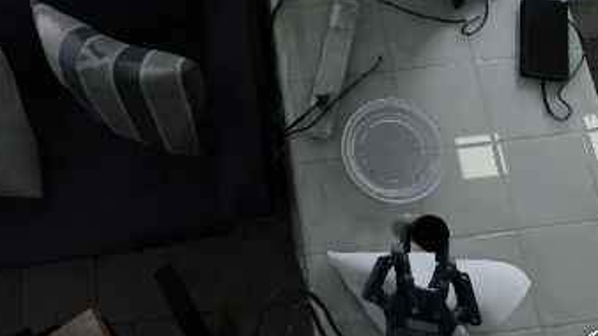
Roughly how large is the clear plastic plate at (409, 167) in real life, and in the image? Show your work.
Actual size ~ 18.6 cm
Edge pixels: (355, 111), (433, 189)
Size in the image = sqrt((433 - 355)**2 + (189 - 111)**2) = 110 px
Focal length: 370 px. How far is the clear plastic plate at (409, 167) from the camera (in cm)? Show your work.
Depth = focal length * actual size / size in the image = 370 * 18.6 / 110 = 62.6 cm
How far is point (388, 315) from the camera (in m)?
0.439
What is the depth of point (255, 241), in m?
1.523
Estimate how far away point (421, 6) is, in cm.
71.8
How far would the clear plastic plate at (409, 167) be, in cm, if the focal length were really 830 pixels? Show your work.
Depth = focal length * actual size / size in the image = 830 * 18.6 / 110 = 140.3 cm
